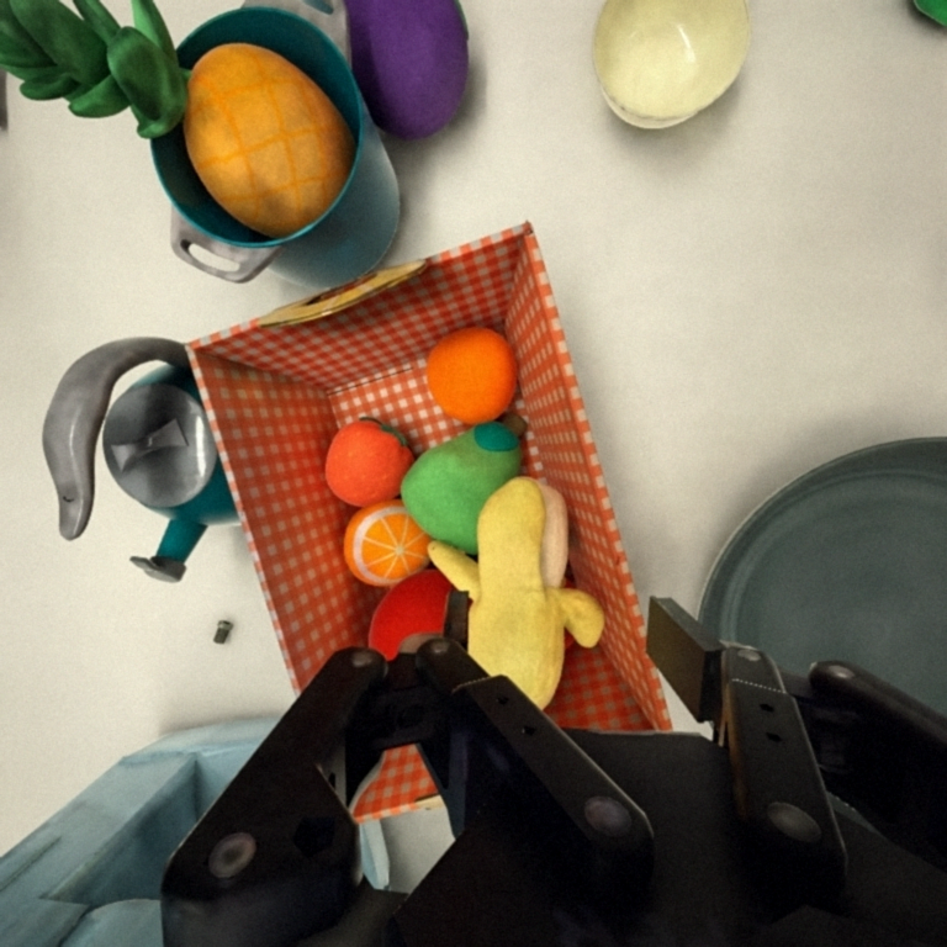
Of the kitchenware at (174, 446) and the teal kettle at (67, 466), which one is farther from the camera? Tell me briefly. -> The kitchenware lies farther out.
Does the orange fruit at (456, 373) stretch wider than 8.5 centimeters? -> no
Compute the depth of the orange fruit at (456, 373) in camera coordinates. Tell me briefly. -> Depth: 25.0 centimeters.
